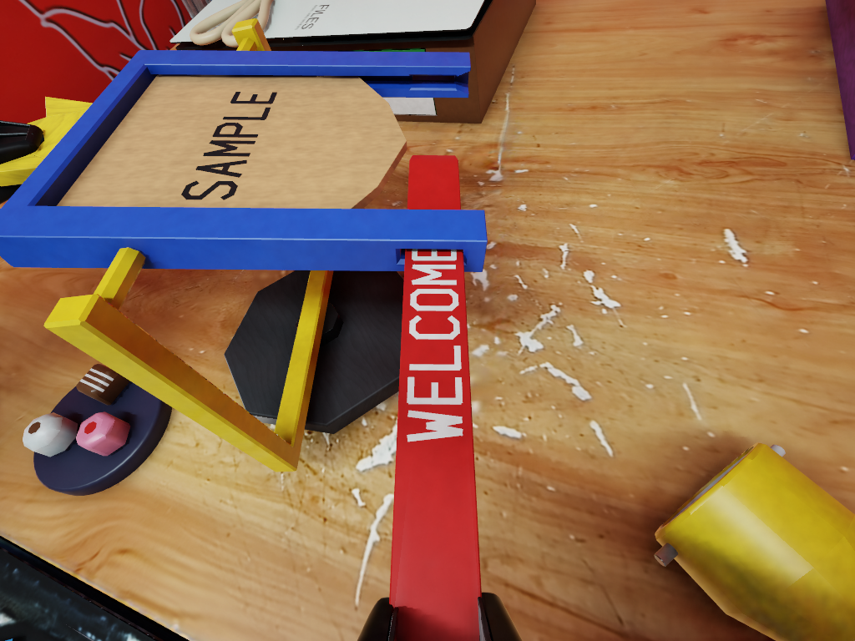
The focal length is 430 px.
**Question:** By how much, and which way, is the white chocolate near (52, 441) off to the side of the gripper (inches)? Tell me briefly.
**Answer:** Close to 8.8 inches to the left.

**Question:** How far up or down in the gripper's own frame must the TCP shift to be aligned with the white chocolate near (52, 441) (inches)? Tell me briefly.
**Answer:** It's 2.4 inches down in the gripper's frame.

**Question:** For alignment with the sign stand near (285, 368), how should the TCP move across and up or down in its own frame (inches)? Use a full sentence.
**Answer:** Move the gripper 3.5 inches to the left and 1.0 inches down.

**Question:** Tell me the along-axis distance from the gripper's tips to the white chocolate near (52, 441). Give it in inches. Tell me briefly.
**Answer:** 6.0 inches ahead.

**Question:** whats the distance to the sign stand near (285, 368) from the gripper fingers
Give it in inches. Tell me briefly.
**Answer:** Distance is 7.8 inches.

